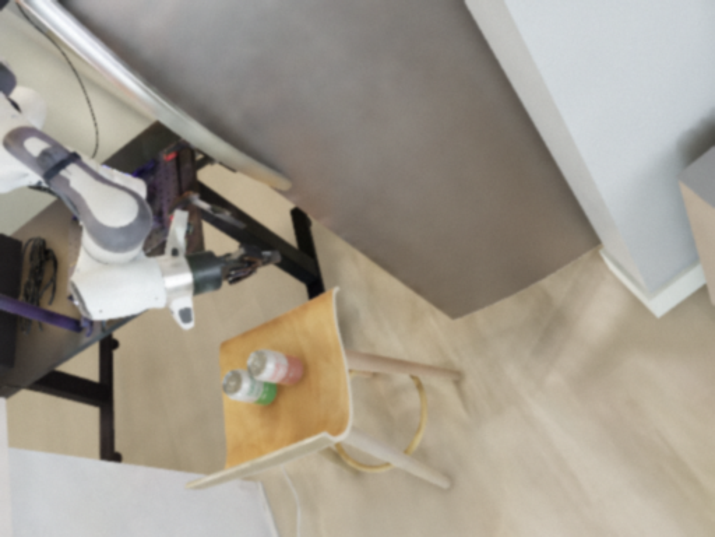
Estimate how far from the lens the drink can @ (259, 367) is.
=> 126 centimetres.
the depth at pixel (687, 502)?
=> 137 centimetres.
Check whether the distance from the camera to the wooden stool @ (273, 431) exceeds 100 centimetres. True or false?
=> True.
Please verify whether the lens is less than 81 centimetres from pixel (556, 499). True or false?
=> False.
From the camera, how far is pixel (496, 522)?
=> 157 centimetres.
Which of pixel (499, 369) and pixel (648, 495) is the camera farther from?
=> Pixel (499, 369).
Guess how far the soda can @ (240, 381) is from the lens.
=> 128 centimetres.
